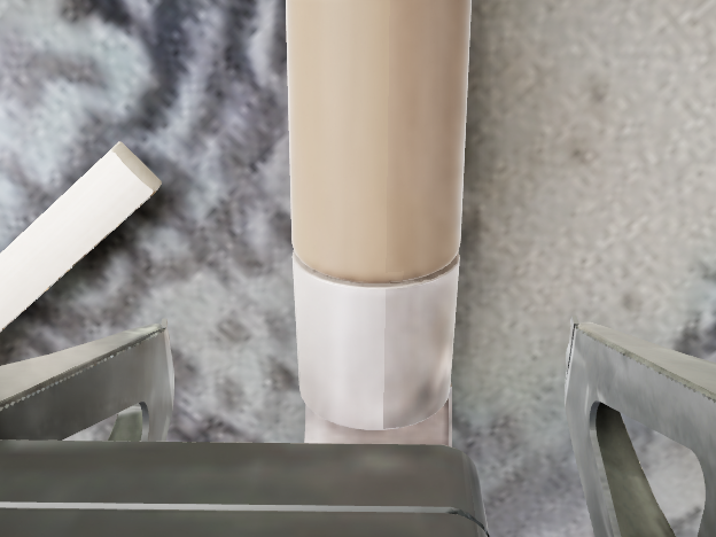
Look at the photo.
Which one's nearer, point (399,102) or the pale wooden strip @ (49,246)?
point (399,102)

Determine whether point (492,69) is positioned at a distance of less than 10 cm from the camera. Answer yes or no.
no

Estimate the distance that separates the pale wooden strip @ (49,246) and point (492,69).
about 9.8 cm

